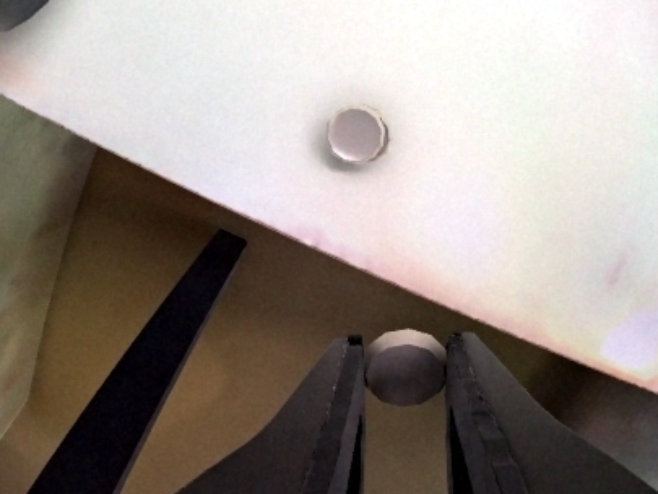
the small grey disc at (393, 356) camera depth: 9.5 cm
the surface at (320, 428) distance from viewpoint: 6.4 cm
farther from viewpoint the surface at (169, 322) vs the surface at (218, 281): the surface at (218, 281)
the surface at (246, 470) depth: 5.4 cm
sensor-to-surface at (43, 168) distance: 69.7 cm
